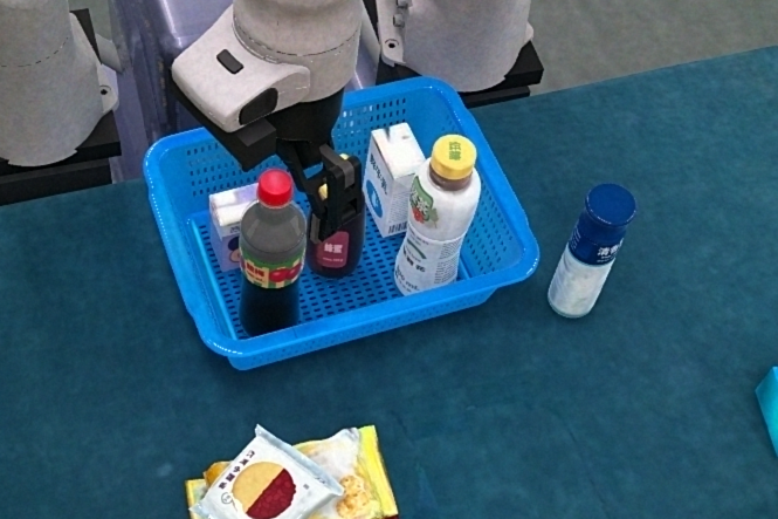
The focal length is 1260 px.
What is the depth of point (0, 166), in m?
1.367
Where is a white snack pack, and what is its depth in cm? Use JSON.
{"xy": [260, 484], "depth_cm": 105.2}
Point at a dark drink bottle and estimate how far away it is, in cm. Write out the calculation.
Position in the image: (275, 238)
Edge pixels: (239, 263), (304, 263)
Size in pixels = 304 - 239 = 65 px
Real size: about 6.0 cm
Depth = focal length * real size / size in pixels = 1260 * 6.0 / 65 = 116.3 cm
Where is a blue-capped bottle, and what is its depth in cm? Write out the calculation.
Position in the image: (584, 265)
Edge pixels: (559, 262), (604, 282)
Size in pixels = sqrt((604 - 559)^2 + (282 - 262)^2) = 49 px
Real size: about 4.9 cm
Depth = focal length * real size / size in pixels = 1260 * 4.9 / 49 = 126.0 cm
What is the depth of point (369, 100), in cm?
133.2
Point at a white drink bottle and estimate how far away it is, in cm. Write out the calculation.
Position in the image: (422, 246)
Edge pixels: (407, 225), (464, 237)
Size in pixels = sqrt((464 - 407)^2 + (237 - 225)^2) = 58 px
Real size: about 5.7 cm
Depth = focal length * real size / size in pixels = 1260 * 5.7 / 58 = 123.8 cm
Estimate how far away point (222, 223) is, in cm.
125.3
